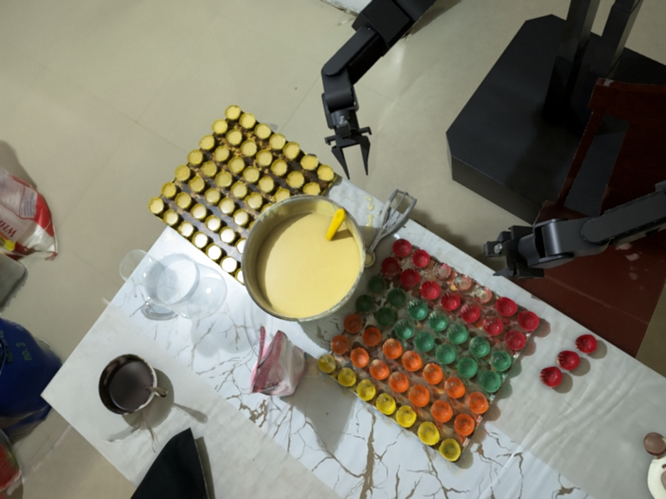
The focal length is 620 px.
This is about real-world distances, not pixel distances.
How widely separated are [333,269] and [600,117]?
2.197 ft

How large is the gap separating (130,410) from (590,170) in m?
1.489

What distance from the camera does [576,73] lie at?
1.801 m

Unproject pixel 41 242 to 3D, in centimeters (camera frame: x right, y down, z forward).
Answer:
(-115.4, -2.7, 247.1)

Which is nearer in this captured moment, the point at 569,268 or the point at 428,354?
the point at 428,354

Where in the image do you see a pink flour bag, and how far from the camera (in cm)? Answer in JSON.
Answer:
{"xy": [289, 361], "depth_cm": 131.7}

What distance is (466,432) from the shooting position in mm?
1285

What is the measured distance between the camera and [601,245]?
1.090 metres

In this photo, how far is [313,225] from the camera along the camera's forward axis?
140.4cm

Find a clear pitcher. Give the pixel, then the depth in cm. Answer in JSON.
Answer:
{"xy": [173, 271], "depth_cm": 142.1}

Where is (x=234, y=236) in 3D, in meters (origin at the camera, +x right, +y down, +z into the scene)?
(-0.240, -0.033, 1.525)

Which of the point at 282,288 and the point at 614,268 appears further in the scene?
the point at 614,268

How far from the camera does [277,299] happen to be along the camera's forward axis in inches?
54.09

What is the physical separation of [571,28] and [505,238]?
66.9 cm

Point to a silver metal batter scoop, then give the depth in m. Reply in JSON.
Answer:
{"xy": [369, 256], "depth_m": 1.444}

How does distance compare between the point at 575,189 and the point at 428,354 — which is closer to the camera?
the point at 428,354

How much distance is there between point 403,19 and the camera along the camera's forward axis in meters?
1.416

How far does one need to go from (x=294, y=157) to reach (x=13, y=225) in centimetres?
146.5

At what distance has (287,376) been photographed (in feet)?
4.294

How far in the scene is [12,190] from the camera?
246.1cm
